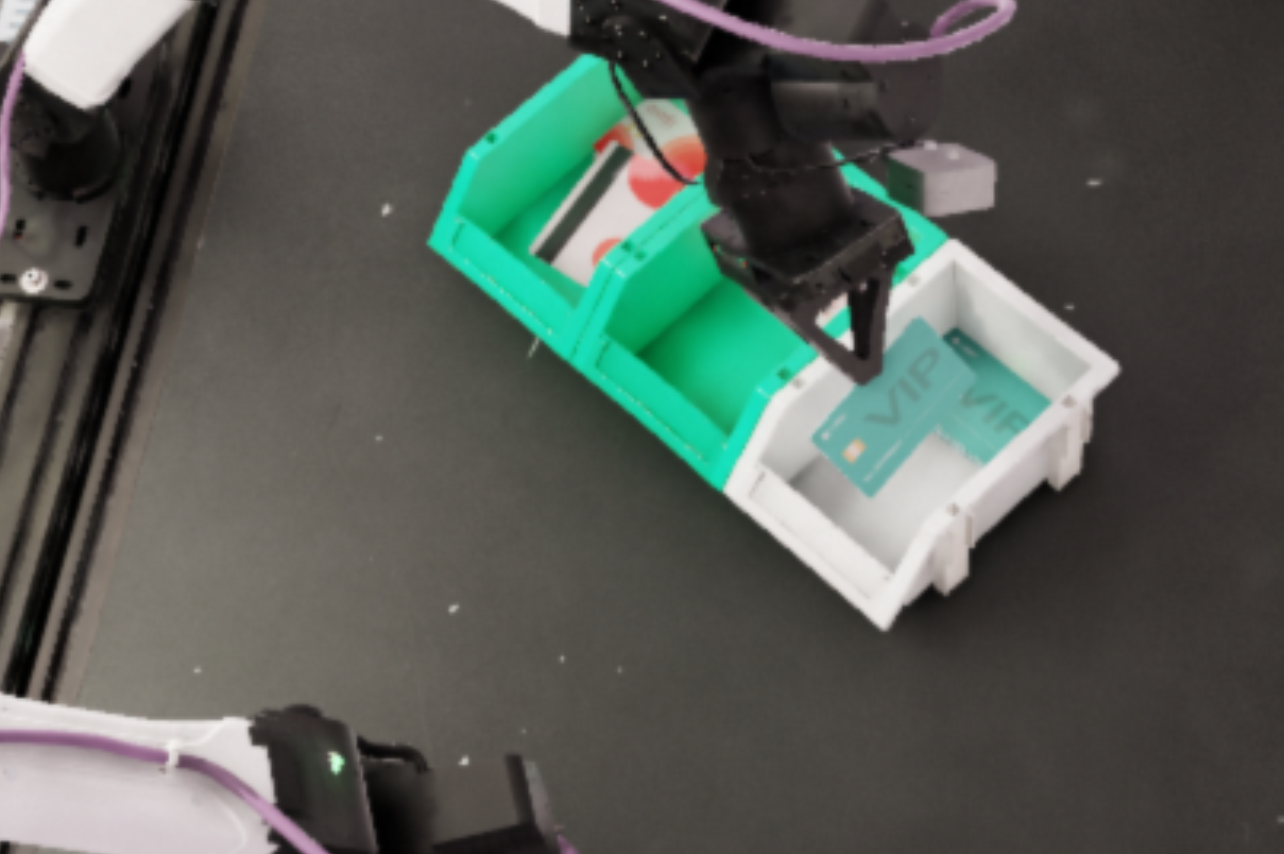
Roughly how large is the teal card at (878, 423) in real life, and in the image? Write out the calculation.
True size: about 8.6 cm
Opposite edges: (838, 469), (948, 345)
Apparent size = sqrt((948 - 838)^2 + (469 - 345)^2) = 166 px
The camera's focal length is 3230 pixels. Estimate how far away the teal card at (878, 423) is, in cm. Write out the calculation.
Distance = focal length * true size / apparent size = 3230 * 8.6 / 166 = 167.3 cm
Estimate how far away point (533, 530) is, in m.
1.812
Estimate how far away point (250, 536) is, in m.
1.843
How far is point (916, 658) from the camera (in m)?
1.729
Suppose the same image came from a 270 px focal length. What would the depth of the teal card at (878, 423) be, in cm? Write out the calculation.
Distance = focal length * true size / apparent size = 270 * 8.6 / 166 = 14.0 cm
